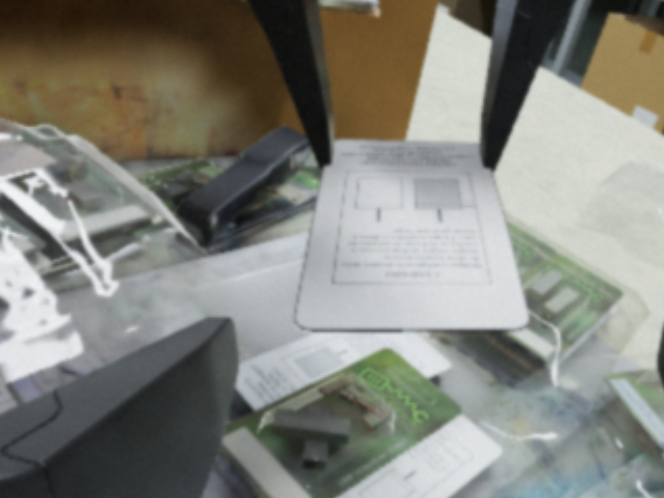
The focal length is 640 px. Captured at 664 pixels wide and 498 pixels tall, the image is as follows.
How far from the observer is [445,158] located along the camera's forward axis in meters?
0.216

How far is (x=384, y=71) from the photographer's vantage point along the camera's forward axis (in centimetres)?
53.9

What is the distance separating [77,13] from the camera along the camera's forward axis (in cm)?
41.9

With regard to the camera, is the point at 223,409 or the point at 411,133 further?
the point at 411,133

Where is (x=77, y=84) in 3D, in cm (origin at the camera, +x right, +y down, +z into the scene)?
(-15.1, -10.0, 43.9)

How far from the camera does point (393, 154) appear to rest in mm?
220

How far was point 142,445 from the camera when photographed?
3.14 inches

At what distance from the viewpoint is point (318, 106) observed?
0.203 meters

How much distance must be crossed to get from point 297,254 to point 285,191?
7.0cm

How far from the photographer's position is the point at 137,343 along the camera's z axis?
326mm

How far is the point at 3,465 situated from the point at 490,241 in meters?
0.131

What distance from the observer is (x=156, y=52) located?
1.477 ft

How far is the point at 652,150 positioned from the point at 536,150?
19.0 cm

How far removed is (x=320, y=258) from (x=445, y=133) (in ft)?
1.656

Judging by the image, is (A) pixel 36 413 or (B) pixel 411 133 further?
(B) pixel 411 133

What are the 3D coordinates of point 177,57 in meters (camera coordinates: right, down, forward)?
(-0.097, -0.124, 0.457)
